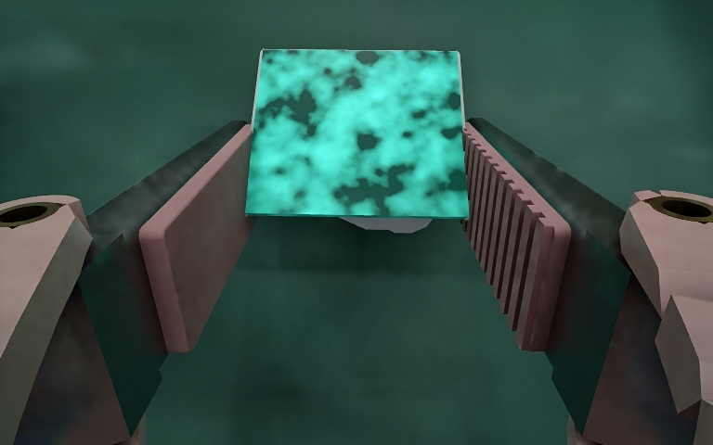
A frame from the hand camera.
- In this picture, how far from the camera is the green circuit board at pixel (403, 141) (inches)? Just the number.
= 3.8
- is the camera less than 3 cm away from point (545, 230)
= no
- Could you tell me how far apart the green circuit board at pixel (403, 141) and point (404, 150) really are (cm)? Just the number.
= 0.2
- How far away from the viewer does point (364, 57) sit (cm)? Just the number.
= 10.4
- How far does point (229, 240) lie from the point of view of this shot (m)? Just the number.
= 0.079
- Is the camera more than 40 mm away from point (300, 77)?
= yes
